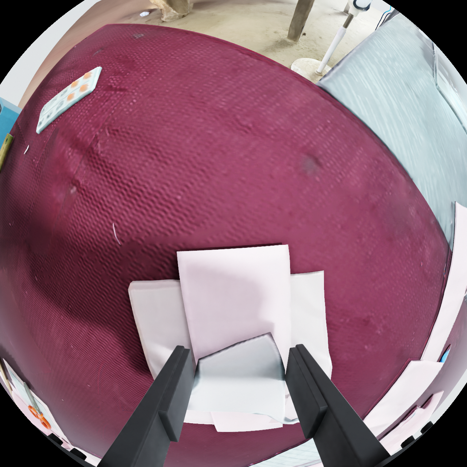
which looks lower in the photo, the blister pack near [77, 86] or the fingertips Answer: the fingertips
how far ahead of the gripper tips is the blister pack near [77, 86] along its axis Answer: 0.9 in
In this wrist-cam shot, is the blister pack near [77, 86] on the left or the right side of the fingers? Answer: left
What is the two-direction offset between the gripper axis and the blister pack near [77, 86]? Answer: 6.0 in to the left, 8.1 in up
